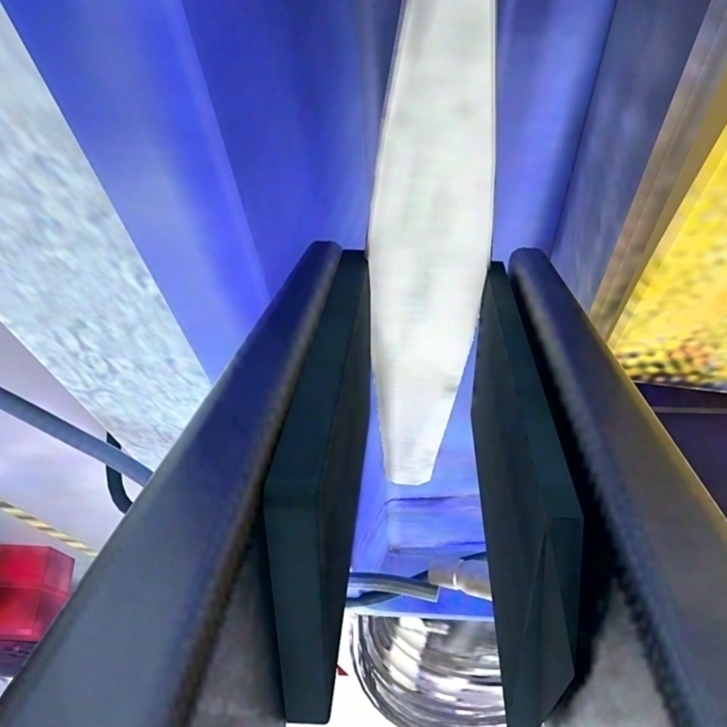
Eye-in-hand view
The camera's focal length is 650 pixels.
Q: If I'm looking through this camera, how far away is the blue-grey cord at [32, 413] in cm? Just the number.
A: 20.1
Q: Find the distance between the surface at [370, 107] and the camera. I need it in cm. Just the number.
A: 9.2
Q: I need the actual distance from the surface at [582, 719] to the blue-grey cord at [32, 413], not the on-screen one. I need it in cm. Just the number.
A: 20.0
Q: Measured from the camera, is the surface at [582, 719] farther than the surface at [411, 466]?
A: No.
